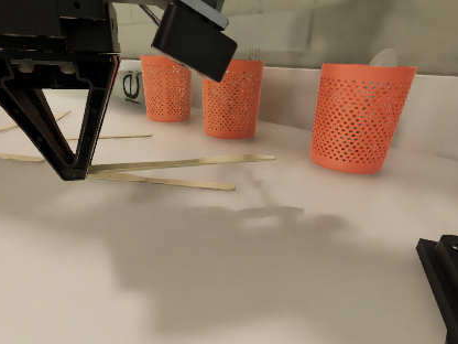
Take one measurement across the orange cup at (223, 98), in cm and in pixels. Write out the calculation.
Real span ~ 8.5 cm
Edge pixels: (202, 97), (259, 101)
Apparent span = sqrt((259 - 202)**2 + (101 - 97)**2) = 57 px
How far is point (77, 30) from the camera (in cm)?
12.0
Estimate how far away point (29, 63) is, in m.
0.132
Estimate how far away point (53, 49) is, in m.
0.131
